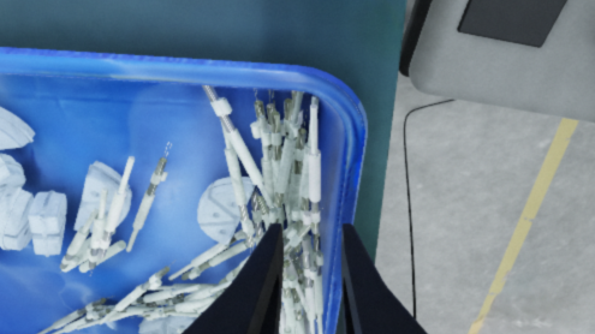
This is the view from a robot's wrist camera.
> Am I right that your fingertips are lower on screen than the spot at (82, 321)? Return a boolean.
False
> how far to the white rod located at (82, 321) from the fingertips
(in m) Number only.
0.203
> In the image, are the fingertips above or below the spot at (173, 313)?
Above
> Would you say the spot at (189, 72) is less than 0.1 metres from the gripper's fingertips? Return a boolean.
True
